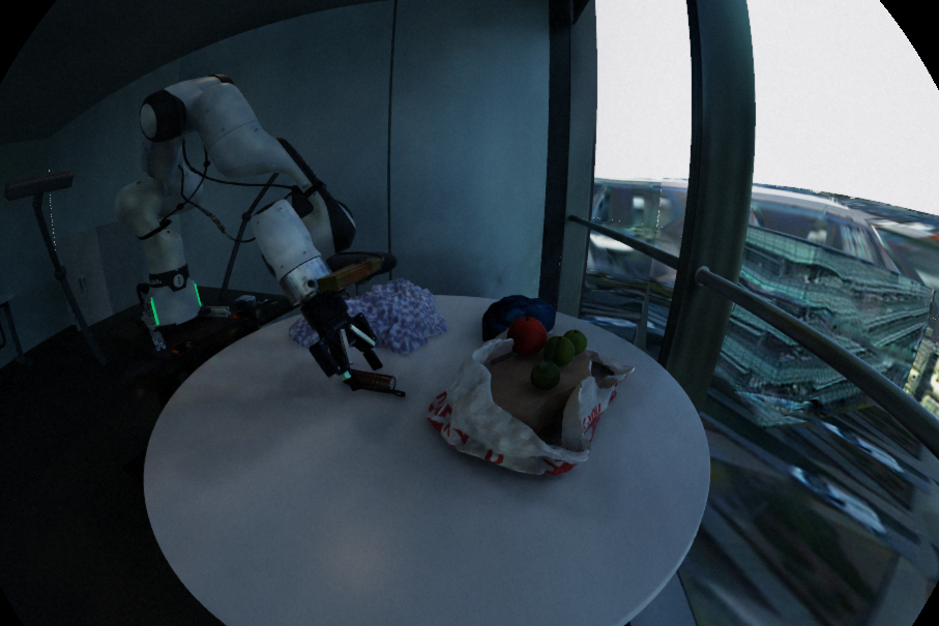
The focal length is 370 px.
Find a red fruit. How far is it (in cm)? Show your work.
Pixel: (527, 339)
Edge pixels: (517, 354), (535, 318)
Span in pixels = √((535 − 517)² + (354 − 318)²) = 40 px
True span ≈ 6.5 cm
Distance from the camera = focal length × true span / span in pixels = 370 × 6.5 / 40 = 60.1 cm
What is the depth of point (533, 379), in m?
0.490
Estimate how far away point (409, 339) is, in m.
0.766
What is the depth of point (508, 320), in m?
0.777
